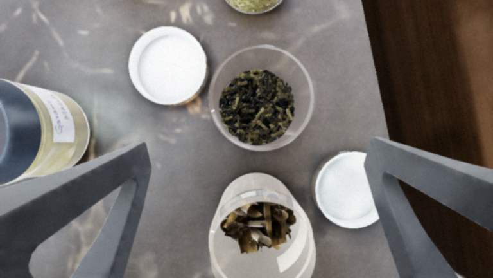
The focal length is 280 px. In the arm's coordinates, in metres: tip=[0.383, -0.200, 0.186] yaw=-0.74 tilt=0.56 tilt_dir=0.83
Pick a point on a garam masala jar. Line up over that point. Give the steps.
Garam masala jar: pixel (61, 114)
Spot straight below the gripper: (250, 141)
Error right in the image ~ -0.169 m
Error up in the image ~ 0.026 m
Image right, in the arm's axes = (cos(yaw), sin(yaw)) = (cos(-0.74), sin(-0.74)) = (0.738, -0.674)
Image up, in the arm's axes = (-sin(yaw), cos(yaw)) = (0.674, 0.738)
Move = error right * image right + error up * image up = -0.169 * (0.738, -0.674) + 0.026 * (0.674, 0.738) = (-0.107, 0.133) m
New position = tip + move = (0.383, -0.200) + (-0.107, 0.133) = (0.276, -0.067) m
Distance to move = sqrt((-0.107)**2 + 0.133**2) = 0.171 m
Lined up to begin with (within 0.02 m)? 0.171 >= 0.02, so no
